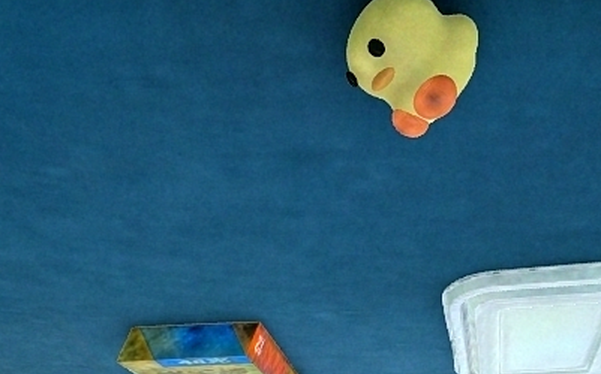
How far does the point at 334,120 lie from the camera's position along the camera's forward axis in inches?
8.43

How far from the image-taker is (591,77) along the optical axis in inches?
7.40

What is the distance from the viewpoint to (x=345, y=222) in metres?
0.268

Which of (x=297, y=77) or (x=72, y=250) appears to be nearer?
(x=297, y=77)

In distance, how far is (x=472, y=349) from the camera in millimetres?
382

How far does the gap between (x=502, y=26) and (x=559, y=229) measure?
0.124 metres

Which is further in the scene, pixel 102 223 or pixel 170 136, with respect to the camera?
pixel 102 223

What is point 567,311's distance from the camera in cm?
31.7

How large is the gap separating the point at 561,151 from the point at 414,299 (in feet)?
0.463

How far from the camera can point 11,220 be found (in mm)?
285

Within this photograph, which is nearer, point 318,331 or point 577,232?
point 577,232

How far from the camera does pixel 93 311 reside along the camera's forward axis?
0.368m

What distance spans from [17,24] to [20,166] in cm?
7.6

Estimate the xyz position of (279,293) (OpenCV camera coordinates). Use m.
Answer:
(-0.011, 0.061, 0.333)

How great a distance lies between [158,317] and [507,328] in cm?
21.4

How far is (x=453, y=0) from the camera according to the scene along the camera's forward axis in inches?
6.71

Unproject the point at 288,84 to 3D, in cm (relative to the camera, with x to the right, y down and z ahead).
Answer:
(-0.3, -3.3, 20.2)

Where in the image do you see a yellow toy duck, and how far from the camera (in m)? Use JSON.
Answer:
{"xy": [418, 75], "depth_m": 0.159}
